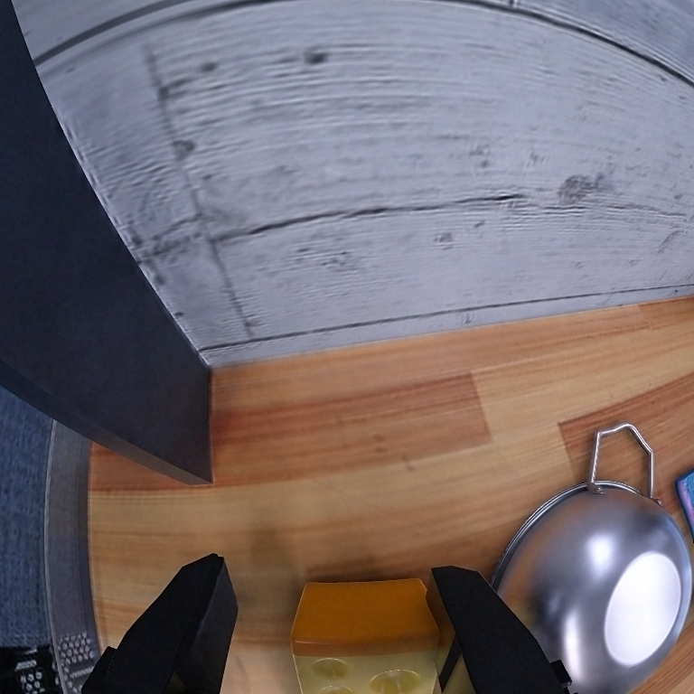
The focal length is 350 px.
From where the camera sits, does the spot at pixel (496, 598) lie nearer than the spot at pixel (383, 597)?
Answer: yes
Let me know the depth of the spot at pixel (511, 585). Measure in inches.
Answer: It's 3.3 in away.
Is the camera more than 6 in away from the spot at pixel (217, 624)?
Answer: no
Of the spot at pixel (662, 568) and the spot at pixel (509, 671), which is a longer way from the camera?
Answer: The spot at pixel (662, 568) is more distant.
In three-dimensional space, how far apart are the spot at pixel (559, 606) and the spot at pixel (496, 598)? Measure in inches.
Answer: roughly 1.3 in
Guess how far the spot at pixel (559, 606) is from the lens. Measure in inches.
Answer: Its depth is about 2.7 in.
how far apart the spot at pixel (509, 671) and the spot at pixel (383, 597)
Measure in inches.
Answer: About 1.8 in apart.
